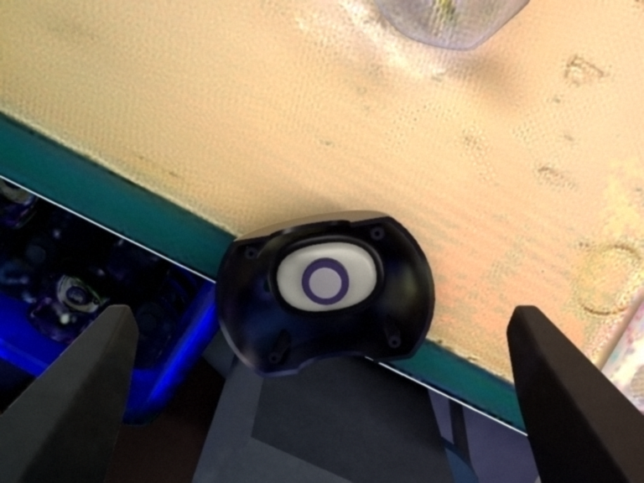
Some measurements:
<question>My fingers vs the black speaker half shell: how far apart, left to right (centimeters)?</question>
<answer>0.5 centimetres right.</answer>
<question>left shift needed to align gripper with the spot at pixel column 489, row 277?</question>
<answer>No.</answer>
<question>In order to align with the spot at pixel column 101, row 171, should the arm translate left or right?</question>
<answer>Left.</answer>
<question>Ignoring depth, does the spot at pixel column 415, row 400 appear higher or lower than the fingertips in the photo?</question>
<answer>Lower.</answer>
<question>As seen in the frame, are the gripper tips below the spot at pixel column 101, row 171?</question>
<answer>Yes.</answer>
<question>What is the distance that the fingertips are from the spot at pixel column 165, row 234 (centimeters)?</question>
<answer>14.4 centimetres.</answer>
